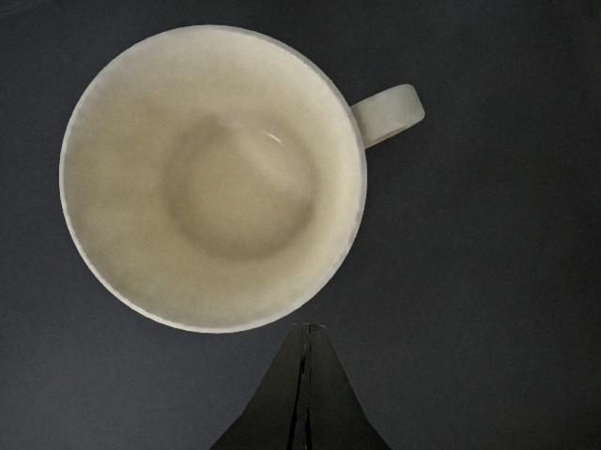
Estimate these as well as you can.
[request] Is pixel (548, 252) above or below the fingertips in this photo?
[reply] above
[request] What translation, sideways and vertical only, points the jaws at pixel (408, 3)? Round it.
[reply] right by 4 centimeters, up by 5 centimeters
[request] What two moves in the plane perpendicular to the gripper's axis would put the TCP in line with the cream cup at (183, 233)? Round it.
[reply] left by 5 centimeters, down by 3 centimeters
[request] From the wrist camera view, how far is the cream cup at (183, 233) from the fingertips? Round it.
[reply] 11 centimeters
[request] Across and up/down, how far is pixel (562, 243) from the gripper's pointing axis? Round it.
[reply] right by 11 centimeters, down by 4 centimeters
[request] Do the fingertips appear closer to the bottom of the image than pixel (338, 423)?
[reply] no
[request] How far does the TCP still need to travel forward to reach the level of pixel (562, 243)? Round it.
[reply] 10 centimeters
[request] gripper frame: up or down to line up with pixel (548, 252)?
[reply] down
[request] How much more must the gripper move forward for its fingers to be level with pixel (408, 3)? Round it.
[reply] 15 centimeters
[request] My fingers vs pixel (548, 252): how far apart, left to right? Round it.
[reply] right by 10 centimeters
